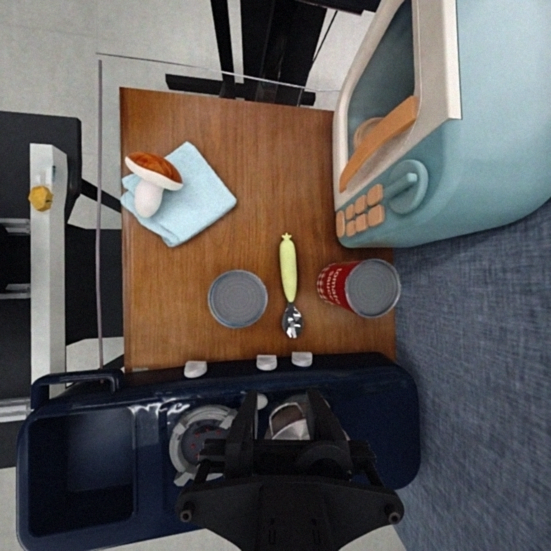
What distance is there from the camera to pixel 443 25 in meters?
0.115

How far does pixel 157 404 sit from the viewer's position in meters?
0.191

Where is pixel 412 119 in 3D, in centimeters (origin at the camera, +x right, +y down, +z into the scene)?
(10.9, -12.4, 13.4)

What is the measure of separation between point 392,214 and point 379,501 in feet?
0.629

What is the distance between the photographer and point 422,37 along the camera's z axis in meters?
0.129

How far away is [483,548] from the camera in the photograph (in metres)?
0.180

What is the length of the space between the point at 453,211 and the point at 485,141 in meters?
0.045

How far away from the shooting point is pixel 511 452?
0.158 meters

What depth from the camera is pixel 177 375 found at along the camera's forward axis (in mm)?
212

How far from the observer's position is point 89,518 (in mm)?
186

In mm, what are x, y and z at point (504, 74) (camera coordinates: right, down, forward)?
(163, -142, 120)

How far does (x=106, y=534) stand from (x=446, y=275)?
0.484m

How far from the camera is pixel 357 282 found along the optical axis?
188 mm

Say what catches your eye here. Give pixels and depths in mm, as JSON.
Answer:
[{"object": "red tomato sauce can", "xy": [374, 289], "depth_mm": 191}, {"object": "spoon", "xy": [289, 320], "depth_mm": 257}]

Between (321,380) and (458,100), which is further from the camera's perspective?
(321,380)

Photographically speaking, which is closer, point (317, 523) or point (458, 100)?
point (317, 523)

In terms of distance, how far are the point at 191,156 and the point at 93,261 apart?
77.5cm

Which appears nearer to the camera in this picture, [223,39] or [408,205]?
[408,205]
